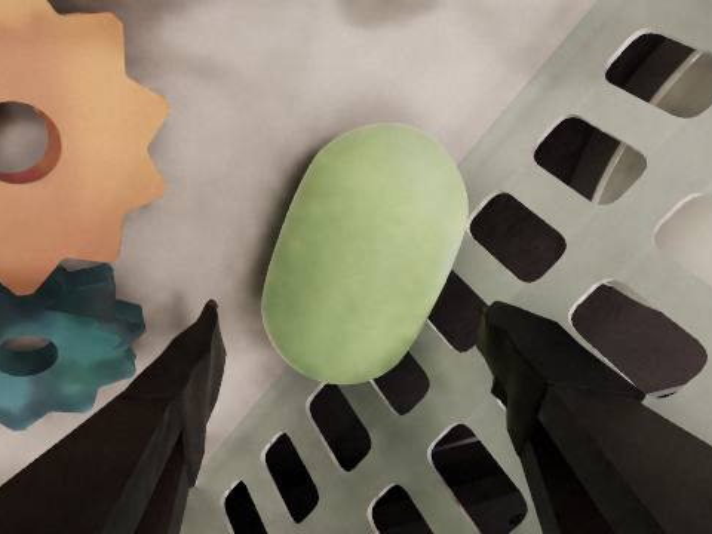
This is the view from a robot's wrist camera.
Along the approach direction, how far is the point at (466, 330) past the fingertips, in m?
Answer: 0.07 m
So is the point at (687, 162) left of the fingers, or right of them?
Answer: right
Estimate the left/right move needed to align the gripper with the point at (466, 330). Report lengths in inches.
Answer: right by 2 in
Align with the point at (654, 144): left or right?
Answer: right
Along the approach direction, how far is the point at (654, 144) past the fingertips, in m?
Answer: 0.03 m
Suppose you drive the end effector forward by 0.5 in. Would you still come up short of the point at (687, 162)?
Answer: yep
